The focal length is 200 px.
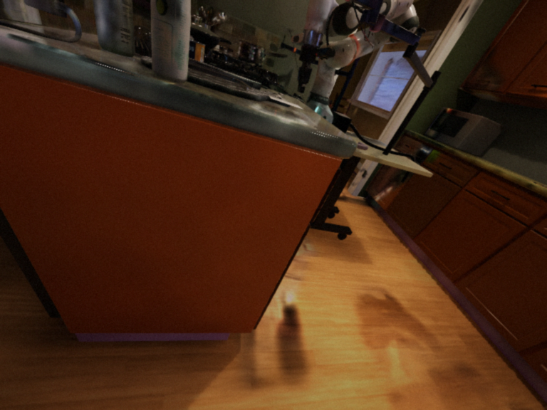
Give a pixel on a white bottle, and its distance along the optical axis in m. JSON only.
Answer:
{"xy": [170, 42], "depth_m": 0.292}

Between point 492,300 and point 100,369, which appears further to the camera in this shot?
point 492,300

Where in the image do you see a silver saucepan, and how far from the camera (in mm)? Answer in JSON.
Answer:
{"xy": [247, 48], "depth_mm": 1158}

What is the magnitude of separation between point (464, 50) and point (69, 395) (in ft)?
10.811

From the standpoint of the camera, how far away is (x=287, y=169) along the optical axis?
390mm

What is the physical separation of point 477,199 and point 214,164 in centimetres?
192.1

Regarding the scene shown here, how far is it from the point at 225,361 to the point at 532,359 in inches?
65.11

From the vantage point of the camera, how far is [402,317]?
1.244 meters

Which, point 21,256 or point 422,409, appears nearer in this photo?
point 21,256

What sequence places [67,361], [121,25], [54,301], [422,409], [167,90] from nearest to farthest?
[167,90], [121,25], [54,301], [67,361], [422,409]

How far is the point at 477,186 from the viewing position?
1461mm

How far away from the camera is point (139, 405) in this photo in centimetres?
63.8

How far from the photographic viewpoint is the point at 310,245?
5.019 ft

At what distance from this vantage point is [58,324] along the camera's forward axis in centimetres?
73.4

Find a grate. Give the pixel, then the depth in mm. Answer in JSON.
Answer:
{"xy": [275, 82], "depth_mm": 861}

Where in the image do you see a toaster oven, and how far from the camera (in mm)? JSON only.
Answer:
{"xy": [473, 138], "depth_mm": 1791}

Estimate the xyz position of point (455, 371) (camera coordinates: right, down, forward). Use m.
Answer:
(0.975, 0.891, 1.065)

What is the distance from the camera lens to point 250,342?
0.879 metres

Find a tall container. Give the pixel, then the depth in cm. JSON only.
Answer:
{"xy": [109, 18], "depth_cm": 33.9}

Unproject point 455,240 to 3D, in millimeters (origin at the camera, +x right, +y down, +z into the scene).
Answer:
(1400, 277, 1530)

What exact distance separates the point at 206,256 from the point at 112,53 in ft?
1.496

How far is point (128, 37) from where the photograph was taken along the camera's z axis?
0.367m
